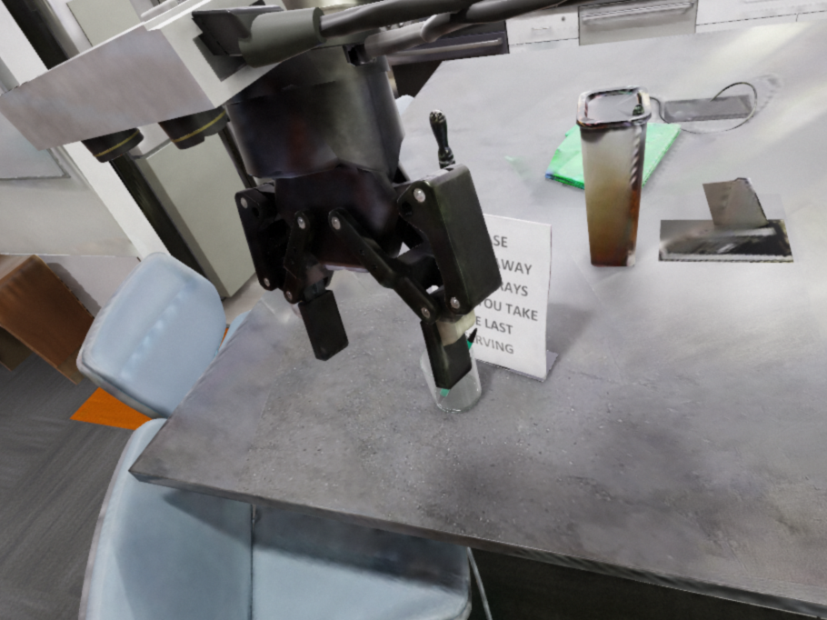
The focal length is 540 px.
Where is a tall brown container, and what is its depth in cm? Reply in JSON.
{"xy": [614, 164], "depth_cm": 85.4}
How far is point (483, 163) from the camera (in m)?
1.41
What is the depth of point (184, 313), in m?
1.53
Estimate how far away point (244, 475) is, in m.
0.81
